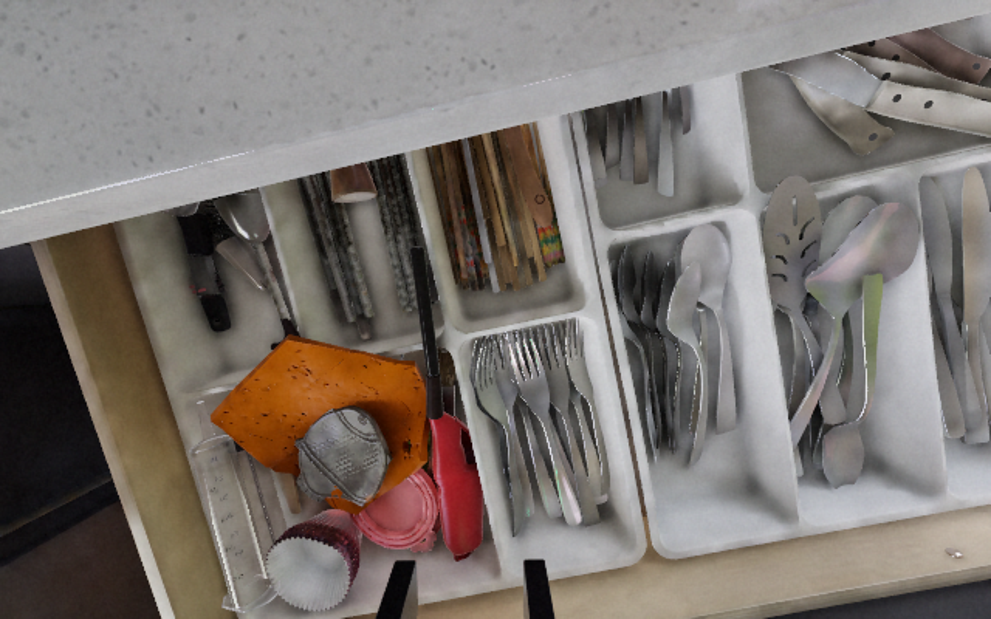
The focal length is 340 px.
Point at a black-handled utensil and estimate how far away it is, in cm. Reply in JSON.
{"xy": [219, 311], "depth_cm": 31.2}
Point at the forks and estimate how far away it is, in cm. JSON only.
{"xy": [587, 441], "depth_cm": 30.9}
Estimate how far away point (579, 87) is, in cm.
15.7
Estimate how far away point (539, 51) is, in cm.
14.4
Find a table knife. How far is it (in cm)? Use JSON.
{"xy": [940, 276], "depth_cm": 29.7}
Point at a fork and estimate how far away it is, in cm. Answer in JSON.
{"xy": [538, 395], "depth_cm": 29.7}
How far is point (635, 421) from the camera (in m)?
0.277
